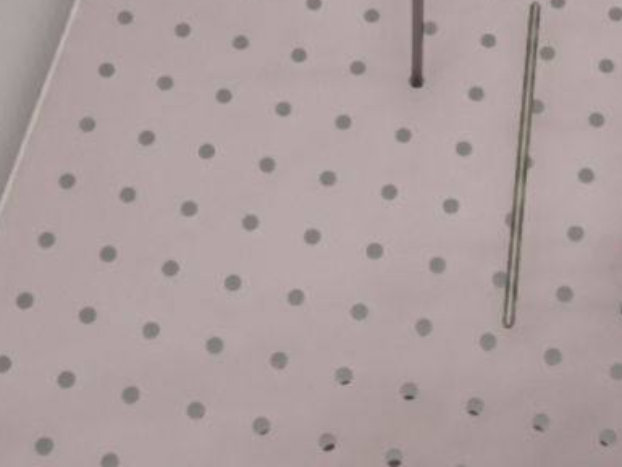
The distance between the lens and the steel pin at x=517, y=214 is 7.1 inches.
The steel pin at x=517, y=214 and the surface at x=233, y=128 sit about 1.8 inches from each other.
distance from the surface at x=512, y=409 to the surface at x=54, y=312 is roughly 2.7 inches
